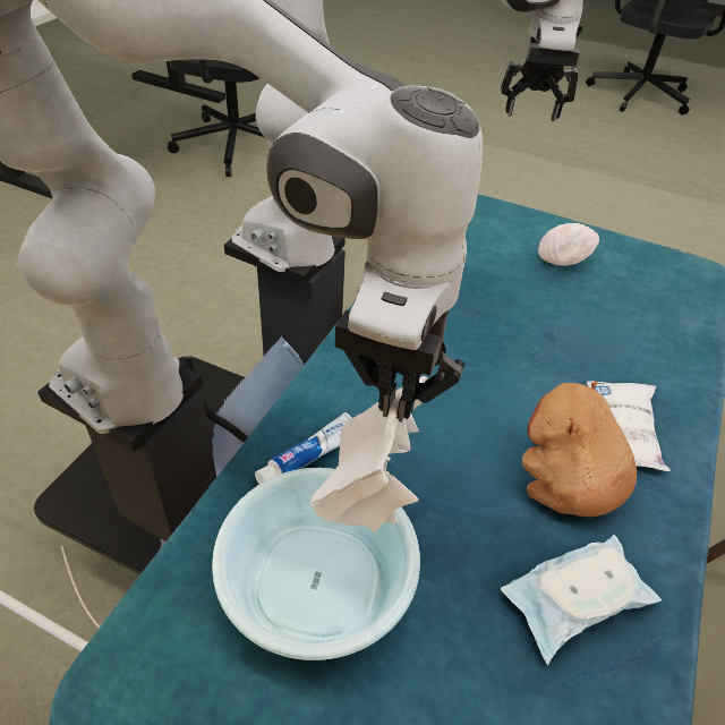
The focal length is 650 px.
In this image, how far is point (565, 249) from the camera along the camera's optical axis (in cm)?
138.3

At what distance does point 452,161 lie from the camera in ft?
1.582

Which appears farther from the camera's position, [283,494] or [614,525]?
[614,525]

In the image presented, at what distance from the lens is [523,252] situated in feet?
4.842

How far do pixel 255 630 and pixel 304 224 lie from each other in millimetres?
480

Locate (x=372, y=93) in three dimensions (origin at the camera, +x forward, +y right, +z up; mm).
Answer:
(576, 9, 238)

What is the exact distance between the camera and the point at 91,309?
863mm

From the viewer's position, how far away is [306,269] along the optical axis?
134.9 cm

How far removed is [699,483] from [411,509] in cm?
47.3

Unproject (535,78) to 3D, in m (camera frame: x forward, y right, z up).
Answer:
(1.296, 0.344, 0.565)

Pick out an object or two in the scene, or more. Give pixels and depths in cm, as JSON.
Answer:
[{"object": "light blue wet wipes pack", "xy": [564, 579], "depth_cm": 85.7}, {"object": "white towel", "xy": [359, 502], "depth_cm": 74.2}, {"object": "brown plush toy", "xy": [590, 472], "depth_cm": 91.3}]

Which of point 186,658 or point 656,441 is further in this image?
point 656,441

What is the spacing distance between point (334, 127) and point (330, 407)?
2.164 feet

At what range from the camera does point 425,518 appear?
973 mm

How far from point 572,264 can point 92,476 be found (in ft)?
4.172

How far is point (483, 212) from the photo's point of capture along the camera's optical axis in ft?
5.200

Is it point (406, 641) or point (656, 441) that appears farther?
point (656, 441)

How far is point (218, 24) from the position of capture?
568 mm
